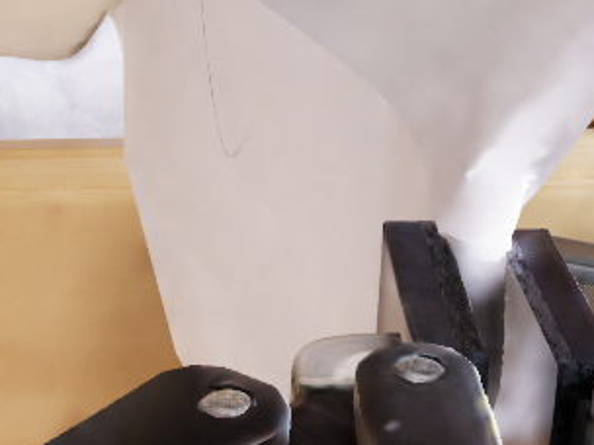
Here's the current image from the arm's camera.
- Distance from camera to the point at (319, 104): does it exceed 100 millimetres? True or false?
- true
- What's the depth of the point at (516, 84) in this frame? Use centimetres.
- 18.0 centimetres
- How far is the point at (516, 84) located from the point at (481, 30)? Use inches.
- 0.8 inches
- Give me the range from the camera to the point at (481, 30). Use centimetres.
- 19.9 centimetres
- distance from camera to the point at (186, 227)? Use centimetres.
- 32.8 centimetres
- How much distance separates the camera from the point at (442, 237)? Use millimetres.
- 162 millimetres
